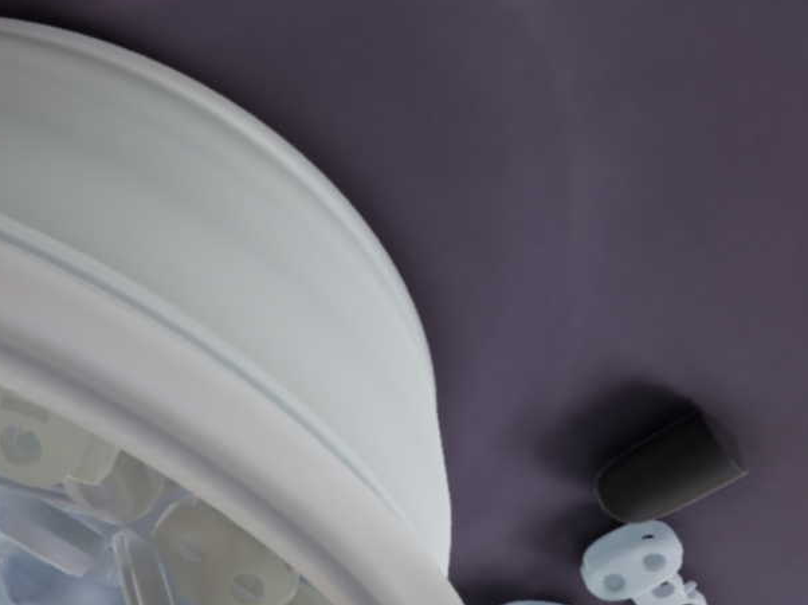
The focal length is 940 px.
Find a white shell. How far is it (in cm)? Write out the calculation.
Pixel: (620, 569)
Endpoints: (585, 583), (676, 537)
Span in pixels = √((676 - 585)² + (583 - 537)²) = 102 px
Real span ≈ 2.2 cm
Distance = focal length · real span / span in pixels = 940 · 2.2 / 102 = 20.3 cm
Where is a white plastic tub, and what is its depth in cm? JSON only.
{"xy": [202, 223], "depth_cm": 11.1}
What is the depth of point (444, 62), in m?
0.146
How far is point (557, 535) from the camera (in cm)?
20.5
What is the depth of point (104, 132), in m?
0.113
